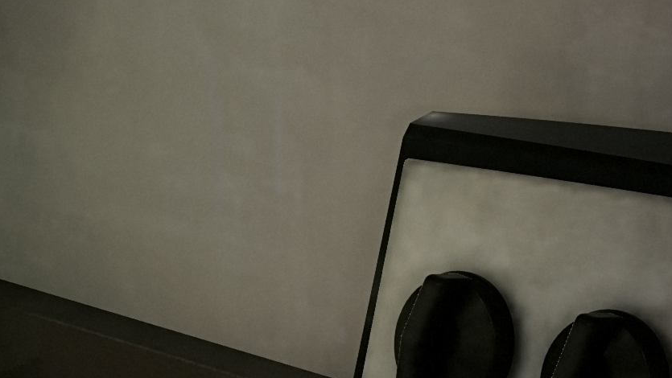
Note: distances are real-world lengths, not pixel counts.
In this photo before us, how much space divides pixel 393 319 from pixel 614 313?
110 millimetres

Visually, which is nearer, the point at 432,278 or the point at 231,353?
the point at 432,278

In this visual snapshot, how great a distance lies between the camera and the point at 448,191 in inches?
48.09

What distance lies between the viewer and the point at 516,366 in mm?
1193

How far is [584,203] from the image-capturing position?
3.866 ft

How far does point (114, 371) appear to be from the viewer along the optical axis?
1.453 m

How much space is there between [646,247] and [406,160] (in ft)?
0.393

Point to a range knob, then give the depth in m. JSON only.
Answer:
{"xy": [467, 324], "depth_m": 1.192}

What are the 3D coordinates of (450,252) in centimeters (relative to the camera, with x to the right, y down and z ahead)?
(4.3, 2.4, 121.8)

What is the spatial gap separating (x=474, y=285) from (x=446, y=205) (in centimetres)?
3.9

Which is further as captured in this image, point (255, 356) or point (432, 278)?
point (255, 356)

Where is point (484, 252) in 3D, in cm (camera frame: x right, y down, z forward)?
(5.6, 2.4, 120.7)

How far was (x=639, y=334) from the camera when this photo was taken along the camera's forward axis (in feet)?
3.764

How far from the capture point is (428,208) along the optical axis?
122.8cm

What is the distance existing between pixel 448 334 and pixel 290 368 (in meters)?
0.224

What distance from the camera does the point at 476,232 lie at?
1.211 meters

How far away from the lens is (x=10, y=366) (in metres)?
1.492

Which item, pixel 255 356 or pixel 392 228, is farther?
pixel 255 356
